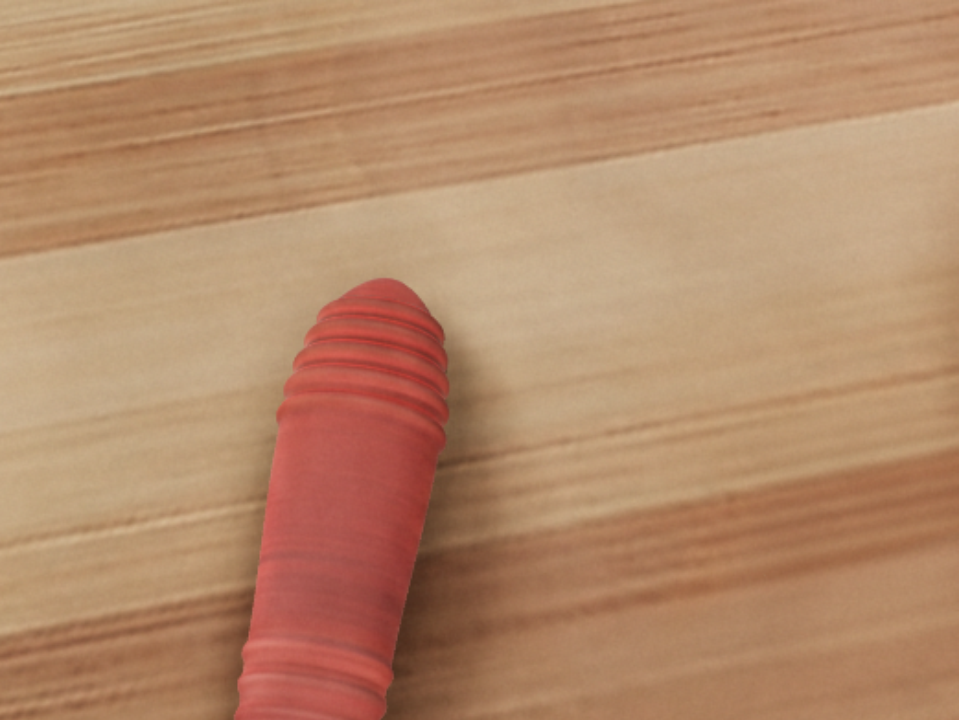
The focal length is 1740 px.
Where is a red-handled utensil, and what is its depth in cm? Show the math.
Position in the image: (332, 673)
Endpoints: (257, 573), (406, 594)
Span in pixels = sqrt((406 - 257)^2 + (594 - 573)^2) = 150 px
Real span: about 1.9 cm
Distance = focal length * real span / span in pixels = 1740 * 1.9 / 150 = 22.0 cm
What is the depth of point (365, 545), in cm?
21.6
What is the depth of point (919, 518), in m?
0.24
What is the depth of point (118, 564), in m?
0.23
